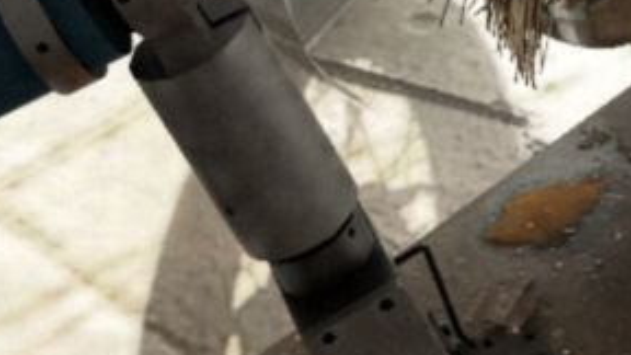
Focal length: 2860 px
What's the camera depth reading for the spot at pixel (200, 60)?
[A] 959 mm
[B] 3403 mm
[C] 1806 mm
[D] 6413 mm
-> A
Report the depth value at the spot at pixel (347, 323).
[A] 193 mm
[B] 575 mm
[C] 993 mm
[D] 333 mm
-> C
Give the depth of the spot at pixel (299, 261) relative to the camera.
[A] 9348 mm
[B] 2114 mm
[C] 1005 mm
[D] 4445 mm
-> C
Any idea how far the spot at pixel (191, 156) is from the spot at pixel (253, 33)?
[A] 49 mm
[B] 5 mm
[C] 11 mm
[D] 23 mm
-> A
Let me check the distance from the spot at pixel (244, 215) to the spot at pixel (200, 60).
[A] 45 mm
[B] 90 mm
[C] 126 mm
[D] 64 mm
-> D
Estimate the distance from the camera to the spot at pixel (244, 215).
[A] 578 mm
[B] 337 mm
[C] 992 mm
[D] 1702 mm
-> C
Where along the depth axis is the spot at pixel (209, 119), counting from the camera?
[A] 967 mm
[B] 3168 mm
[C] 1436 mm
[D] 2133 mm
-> A
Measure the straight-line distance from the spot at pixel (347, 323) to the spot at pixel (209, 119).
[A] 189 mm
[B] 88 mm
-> B
